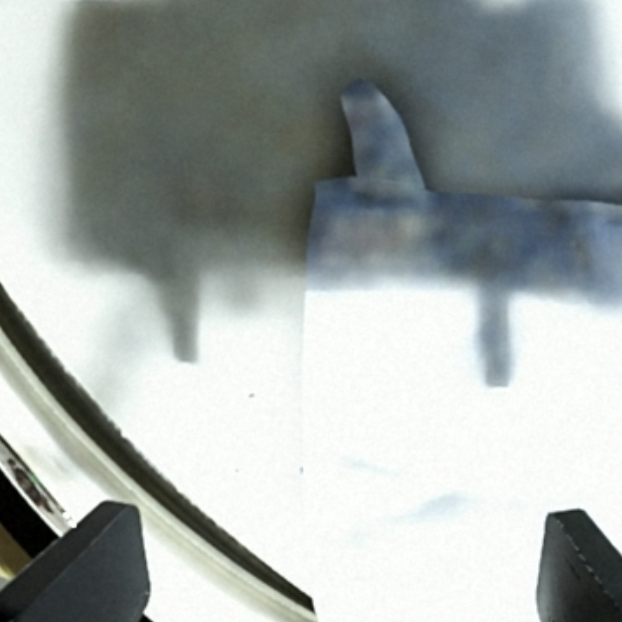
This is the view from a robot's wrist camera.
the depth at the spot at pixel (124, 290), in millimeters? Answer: 133
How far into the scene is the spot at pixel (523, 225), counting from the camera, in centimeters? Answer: 11.6
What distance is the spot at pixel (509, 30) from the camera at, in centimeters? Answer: 11.3
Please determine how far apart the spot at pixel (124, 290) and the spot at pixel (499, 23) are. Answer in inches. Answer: 4.8
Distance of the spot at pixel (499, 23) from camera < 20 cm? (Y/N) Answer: Y
